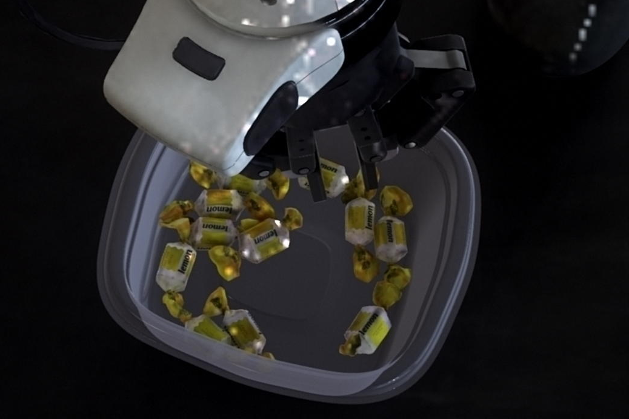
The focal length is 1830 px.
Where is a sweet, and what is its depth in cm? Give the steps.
Position in the image: (364, 270)
Opposite edges: (357, 189), (365, 282)
Apparent span = √((365 − 357)² + (282 − 189)²) = 93 px
Real span ≈ 5.0 cm
Depth = focal length × real span ÷ apparent span = 1830 × 5.0 ÷ 93 = 98.4 cm
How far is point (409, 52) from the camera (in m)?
0.802
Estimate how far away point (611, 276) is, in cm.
94.6
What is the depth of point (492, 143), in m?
0.980
